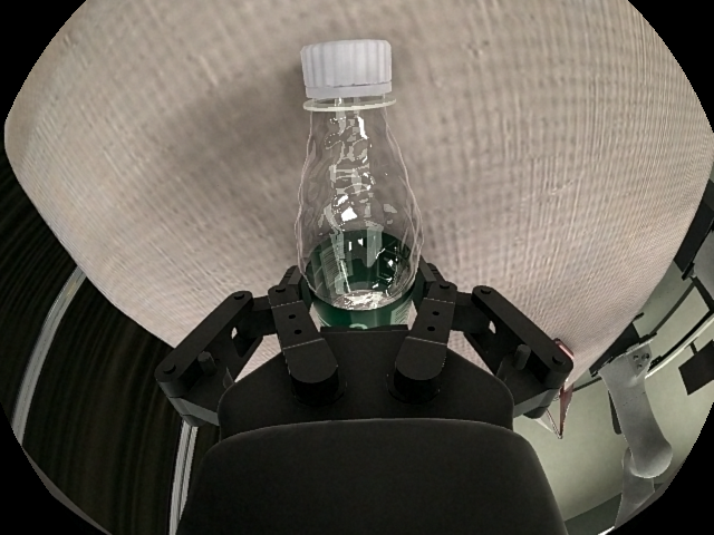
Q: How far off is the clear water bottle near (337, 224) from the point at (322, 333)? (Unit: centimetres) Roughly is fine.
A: 4 centimetres.
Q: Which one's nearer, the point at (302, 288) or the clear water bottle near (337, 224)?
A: The clear water bottle near (337, 224).
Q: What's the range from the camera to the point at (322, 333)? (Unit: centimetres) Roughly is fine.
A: 9 centimetres.
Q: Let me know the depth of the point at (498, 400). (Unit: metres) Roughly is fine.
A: 0.06 metres.
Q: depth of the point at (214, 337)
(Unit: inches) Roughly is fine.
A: 3 inches.
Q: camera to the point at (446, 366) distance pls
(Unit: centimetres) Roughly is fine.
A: 7 centimetres.
